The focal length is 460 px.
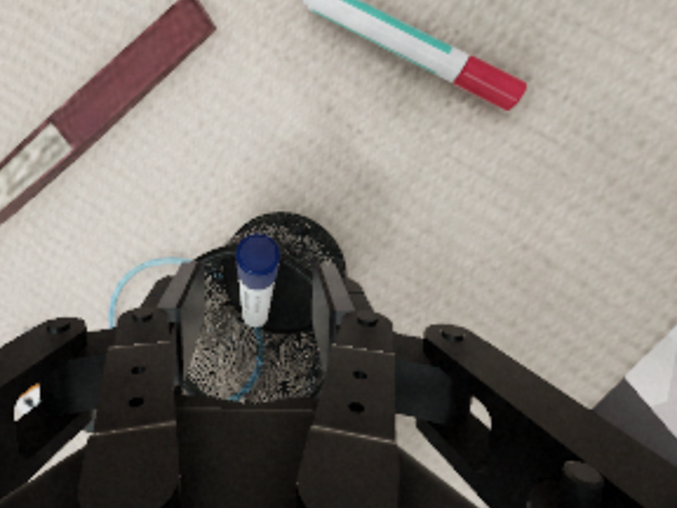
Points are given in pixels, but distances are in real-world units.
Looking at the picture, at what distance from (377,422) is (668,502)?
39mm

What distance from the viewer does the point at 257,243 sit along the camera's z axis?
0.589 feet

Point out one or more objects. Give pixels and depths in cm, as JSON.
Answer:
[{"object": "dark red strip", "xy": [76, 139], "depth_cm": 29.4}]

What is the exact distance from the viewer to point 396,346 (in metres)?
0.116

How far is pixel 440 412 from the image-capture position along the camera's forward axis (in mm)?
114

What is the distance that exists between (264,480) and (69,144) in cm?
31.0

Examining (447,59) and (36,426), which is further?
(447,59)

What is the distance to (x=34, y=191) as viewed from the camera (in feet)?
1.033

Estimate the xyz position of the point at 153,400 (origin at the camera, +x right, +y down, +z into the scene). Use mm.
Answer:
(-30, 24, 73)

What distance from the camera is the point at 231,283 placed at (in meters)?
0.313

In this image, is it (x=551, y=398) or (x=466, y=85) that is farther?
(x=466, y=85)

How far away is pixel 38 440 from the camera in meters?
0.094

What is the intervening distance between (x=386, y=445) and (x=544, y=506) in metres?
0.031

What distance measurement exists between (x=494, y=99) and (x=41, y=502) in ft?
0.879

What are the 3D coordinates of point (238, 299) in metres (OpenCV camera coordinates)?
(-0.071, 0.031, 0.316)

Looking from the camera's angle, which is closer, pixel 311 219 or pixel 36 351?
pixel 36 351

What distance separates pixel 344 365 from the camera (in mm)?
88

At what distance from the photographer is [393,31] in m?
0.254
